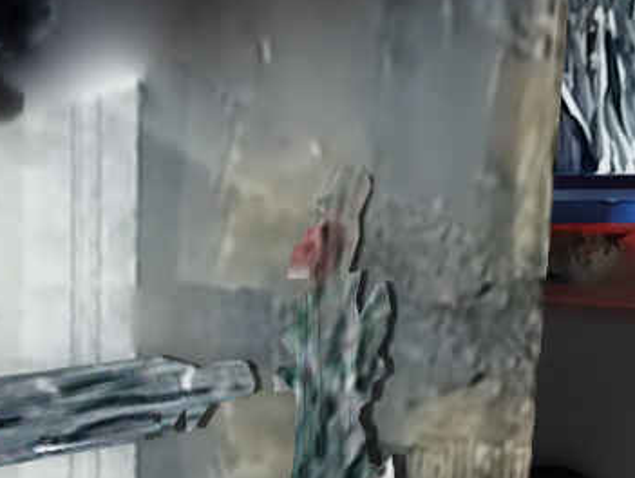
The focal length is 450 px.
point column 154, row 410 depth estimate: 0.149 m
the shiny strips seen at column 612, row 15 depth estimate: 0.223 m
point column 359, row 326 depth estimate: 0.138 m
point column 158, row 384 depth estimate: 0.149 m
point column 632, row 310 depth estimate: 0.468 m
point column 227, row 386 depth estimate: 0.146 m
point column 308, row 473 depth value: 0.137 m
